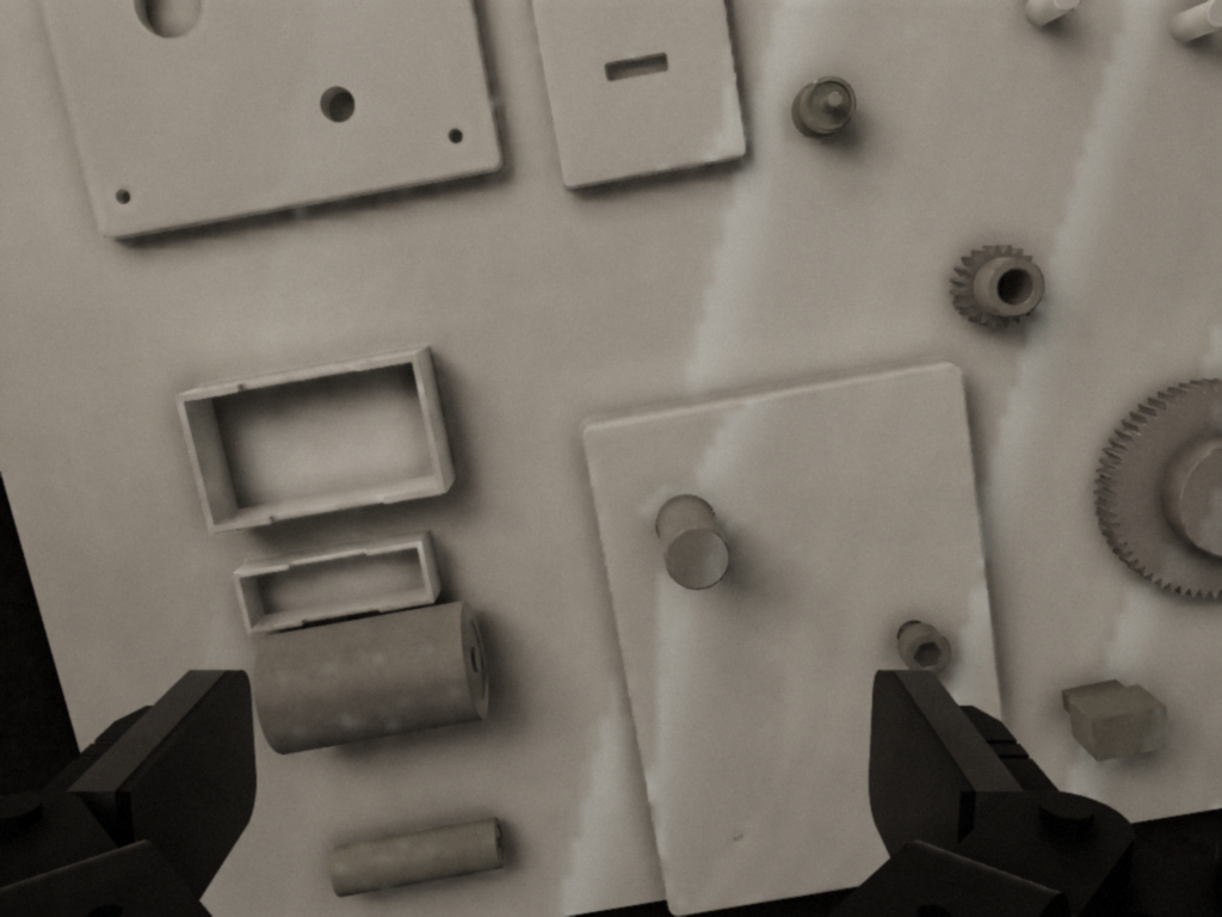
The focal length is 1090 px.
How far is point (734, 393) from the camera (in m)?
0.310
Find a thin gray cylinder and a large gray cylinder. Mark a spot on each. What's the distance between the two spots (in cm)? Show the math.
Thin gray cylinder: at (349, 861), depth: about 32.2 cm
Large gray cylinder: at (316, 670), depth: about 29.2 cm
Difference in the image plane: about 6.2 cm
Depth difference = 32.2 - 29.2 = 3.0 cm
Total distance = sqrt(difference in the image plane^2 + depth difference^2) = sqrt(6.2^2 + 3.0^2) = 6.9 cm
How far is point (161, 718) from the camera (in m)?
0.130
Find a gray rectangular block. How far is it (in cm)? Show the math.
Position in the image: (1112, 715)
Opposite edges: (1071, 727), (1166, 708)
Apparent size = sqrt((1166 - 1071)^2 + (727 - 708)^2) = 97 px
Actual size: about 2.6 cm
Depth = focal length * actual size / apparent size = 1090 * 2.6 / 97 = 29.2 cm
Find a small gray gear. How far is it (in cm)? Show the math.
Position in the image: (1028, 291)
Opposite edges: (957, 285), (1044, 285)
Apparent size = 1044 - 957 = 87 px
Actual size: about 2.5 cm
Depth = focal length * actual size / apparent size = 1090 * 2.5 / 87 = 31.3 cm
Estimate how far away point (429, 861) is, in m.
0.320
